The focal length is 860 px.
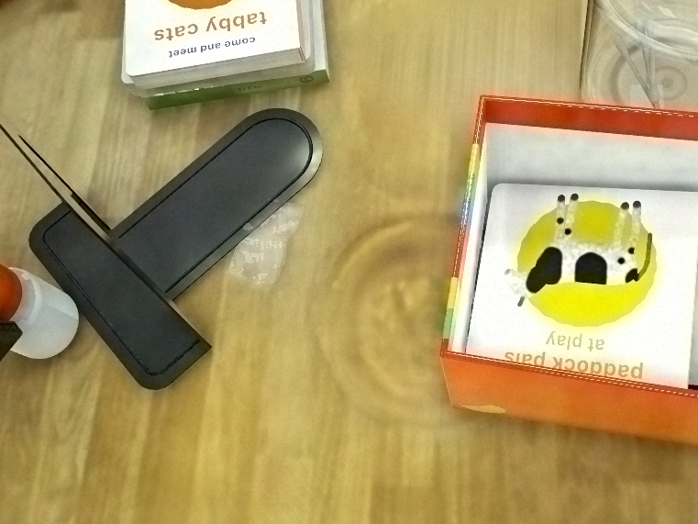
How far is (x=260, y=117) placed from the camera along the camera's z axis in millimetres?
449

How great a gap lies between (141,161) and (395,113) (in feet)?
0.445

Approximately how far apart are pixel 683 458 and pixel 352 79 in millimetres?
246

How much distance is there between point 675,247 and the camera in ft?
1.157

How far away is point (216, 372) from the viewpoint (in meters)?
0.406

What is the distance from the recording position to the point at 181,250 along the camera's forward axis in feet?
1.408

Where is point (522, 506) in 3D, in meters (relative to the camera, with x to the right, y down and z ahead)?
(0.074, 0.104, 0.363)

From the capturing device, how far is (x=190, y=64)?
1.388 feet

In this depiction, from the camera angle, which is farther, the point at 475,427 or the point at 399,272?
the point at 399,272

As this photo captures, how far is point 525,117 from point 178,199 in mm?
190

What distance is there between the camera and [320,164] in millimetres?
436

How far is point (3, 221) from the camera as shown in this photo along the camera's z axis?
0.454 meters

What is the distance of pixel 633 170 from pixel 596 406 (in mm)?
104

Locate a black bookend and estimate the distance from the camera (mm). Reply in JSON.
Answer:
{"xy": [203, 216], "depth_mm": 434}

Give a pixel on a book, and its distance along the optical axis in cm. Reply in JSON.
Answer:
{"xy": [323, 69], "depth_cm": 44.1}

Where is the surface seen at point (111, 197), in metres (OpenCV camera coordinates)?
(-0.123, -0.033, 0.449)

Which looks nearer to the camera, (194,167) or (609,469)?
(609,469)

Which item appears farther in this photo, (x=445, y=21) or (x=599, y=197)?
(x=445, y=21)

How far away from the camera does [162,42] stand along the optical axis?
430mm
